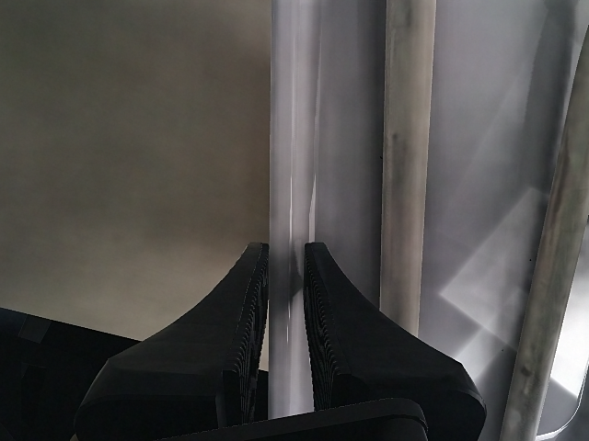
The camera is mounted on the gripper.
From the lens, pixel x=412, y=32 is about 11 centimetres away.
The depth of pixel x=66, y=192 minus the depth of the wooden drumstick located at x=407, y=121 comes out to 11 centimetres.
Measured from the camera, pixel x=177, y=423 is 6 centimetres away.
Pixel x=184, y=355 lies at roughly 6 centimetres from the camera.
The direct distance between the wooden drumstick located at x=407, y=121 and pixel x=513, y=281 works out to 10 centimetres.
